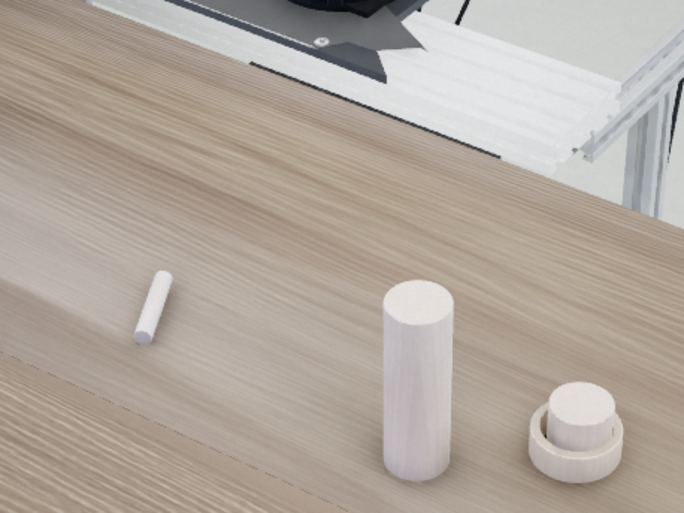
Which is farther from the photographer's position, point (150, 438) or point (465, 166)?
point (465, 166)

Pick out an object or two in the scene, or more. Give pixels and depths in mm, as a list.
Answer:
- ring (595,461): 905 mm
- long cylinder (421,334): 863 mm
- wooden cylinder (572,404): 908 mm
- small thin white stick (156,304): 1004 mm

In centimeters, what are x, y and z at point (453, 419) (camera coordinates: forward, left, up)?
(94.7, -5.1, -7.5)

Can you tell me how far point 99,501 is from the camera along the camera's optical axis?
0.72 metres

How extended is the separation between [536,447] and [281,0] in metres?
0.43

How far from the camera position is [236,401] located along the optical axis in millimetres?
960

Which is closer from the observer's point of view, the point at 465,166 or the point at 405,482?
the point at 405,482

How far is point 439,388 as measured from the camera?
34.86 inches

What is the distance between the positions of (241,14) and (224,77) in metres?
0.07

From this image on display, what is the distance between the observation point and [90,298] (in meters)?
1.02

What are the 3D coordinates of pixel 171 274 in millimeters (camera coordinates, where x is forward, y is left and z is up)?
(1037, 86, -9)

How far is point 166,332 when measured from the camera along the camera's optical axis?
1000 millimetres

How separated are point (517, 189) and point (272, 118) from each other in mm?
149

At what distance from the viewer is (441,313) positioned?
865 mm

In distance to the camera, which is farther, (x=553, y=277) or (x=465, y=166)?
(x=465, y=166)

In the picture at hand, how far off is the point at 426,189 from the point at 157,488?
403 mm

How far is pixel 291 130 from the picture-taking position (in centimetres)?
113.7

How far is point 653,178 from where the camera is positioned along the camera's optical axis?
1.27 m
